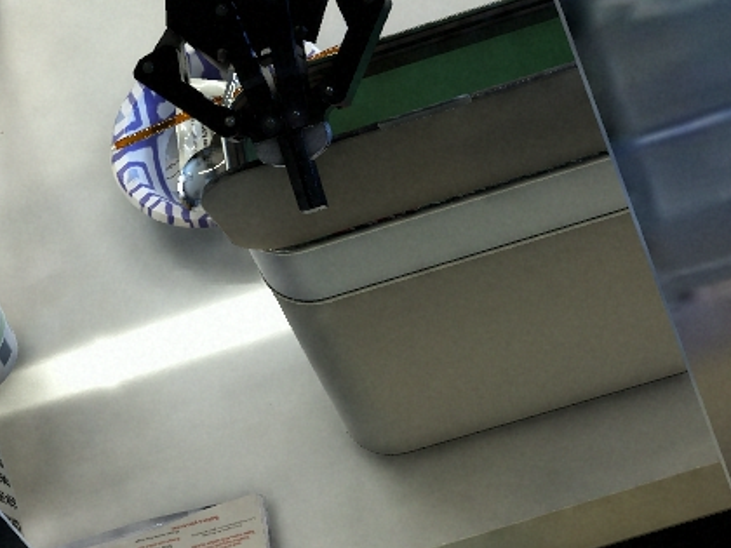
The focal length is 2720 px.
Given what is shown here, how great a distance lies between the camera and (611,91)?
3.601 ft

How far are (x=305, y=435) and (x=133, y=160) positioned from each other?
0.23 metres

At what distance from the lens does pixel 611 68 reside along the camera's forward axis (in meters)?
1.09

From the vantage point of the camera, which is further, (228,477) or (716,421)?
(228,477)

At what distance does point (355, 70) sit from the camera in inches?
49.84

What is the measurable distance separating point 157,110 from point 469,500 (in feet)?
1.17

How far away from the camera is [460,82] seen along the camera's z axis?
1.48 meters

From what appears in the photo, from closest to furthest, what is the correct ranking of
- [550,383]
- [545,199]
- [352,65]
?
[352,65] < [545,199] < [550,383]

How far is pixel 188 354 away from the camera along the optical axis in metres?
1.64

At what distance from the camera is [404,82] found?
147.6 centimetres

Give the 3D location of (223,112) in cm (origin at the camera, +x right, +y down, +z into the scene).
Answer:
(-6.6, -7.6, 127.3)

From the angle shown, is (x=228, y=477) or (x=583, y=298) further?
(x=228, y=477)

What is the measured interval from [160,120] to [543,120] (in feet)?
1.53

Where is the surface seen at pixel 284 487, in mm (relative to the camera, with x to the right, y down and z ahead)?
(-47, 124, 1572)

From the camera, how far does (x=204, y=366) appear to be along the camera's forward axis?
64.38 inches

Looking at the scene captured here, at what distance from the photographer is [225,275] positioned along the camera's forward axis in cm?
166.8

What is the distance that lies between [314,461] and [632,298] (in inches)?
8.82

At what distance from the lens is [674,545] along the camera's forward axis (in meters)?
1.39

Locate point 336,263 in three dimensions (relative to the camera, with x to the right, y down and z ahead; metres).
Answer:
(-0.015, -0.005, 1.406)

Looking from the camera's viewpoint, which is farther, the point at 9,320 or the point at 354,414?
the point at 9,320

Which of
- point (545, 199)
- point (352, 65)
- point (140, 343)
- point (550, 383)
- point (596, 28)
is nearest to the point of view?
point (596, 28)

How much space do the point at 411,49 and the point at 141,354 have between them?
307mm

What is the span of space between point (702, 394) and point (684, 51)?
0.829 ft
